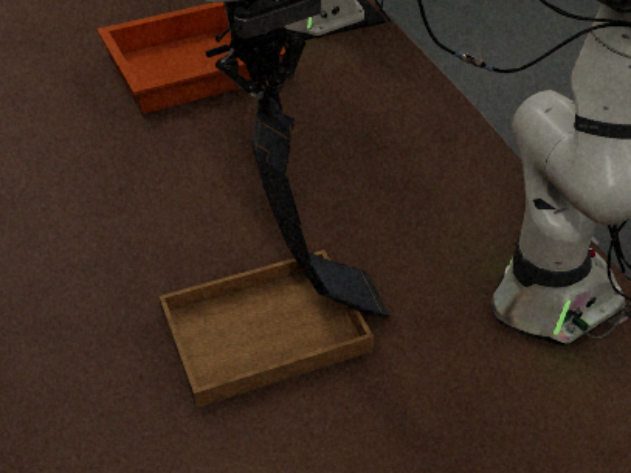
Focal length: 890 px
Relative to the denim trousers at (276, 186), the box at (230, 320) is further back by 0.22 m.
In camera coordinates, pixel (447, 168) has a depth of 1.84 m.
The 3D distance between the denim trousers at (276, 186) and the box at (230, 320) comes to 0.32 m.
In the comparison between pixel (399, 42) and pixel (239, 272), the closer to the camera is pixel (239, 272).
